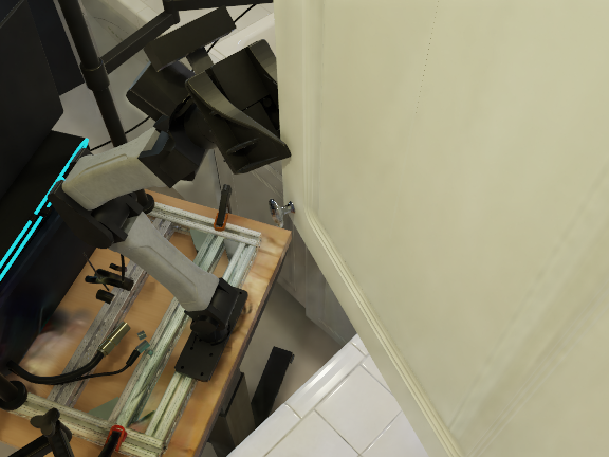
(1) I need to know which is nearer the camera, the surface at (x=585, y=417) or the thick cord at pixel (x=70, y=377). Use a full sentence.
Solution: Comparing the surface at (x=585, y=417) and the thick cord at pixel (x=70, y=377), the smaller distance from the camera belongs to the surface at (x=585, y=417).
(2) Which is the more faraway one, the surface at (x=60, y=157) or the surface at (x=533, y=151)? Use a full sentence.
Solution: For the surface at (x=60, y=157) versus the surface at (x=533, y=151), the deeper object is the surface at (x=60, y=157).
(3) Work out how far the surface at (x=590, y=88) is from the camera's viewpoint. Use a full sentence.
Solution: The distance between the camera and the surface at (x=590, y=88) comes out to 7.3 inches.
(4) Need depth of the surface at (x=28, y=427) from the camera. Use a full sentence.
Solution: The distance between the camera and the surface at (x=28, y=427) comes out to 43.3 inches.
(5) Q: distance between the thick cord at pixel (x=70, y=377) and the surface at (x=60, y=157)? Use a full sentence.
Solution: The direct distance between the thick cord at pixel (x=70, y=377) and the surface at (x=60, y=157) works out to 16.3 inches.
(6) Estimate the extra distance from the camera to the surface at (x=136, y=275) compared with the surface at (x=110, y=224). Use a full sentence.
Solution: Along the optical axis, the surface at (x=136, y=275) is offset behind the surface at (x=110, y=224) by 14.0 inches.
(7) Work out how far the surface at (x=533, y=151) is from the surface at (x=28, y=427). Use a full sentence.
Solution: The surface at (x=28, y=427) lies at a distance from the surface at (x=533, y=151) of about 44.4 inches.
